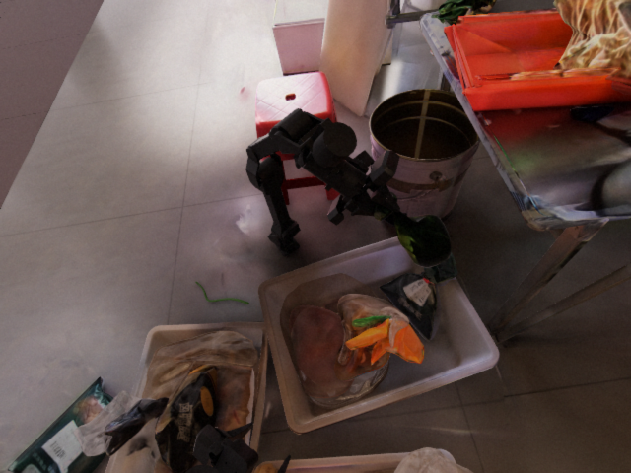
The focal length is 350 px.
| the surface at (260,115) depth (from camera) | 41.8 inches |
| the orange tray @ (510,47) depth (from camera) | 29.2 inches |
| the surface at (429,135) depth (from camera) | 46.3 inches |
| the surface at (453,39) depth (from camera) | 29.3 inches |
